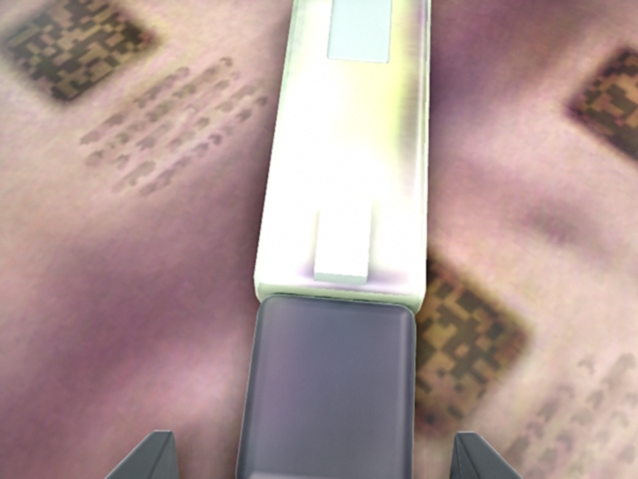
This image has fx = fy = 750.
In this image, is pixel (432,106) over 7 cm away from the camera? yes
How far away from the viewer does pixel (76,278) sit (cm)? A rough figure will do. Approximately 13 cm.
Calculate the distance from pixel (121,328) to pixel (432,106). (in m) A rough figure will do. 0.07 m
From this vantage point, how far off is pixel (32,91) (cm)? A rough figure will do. 15 cm or so.
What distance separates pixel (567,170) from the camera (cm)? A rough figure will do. Approximately 14 cm.
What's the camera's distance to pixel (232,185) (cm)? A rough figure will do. 14 cm, roughly.
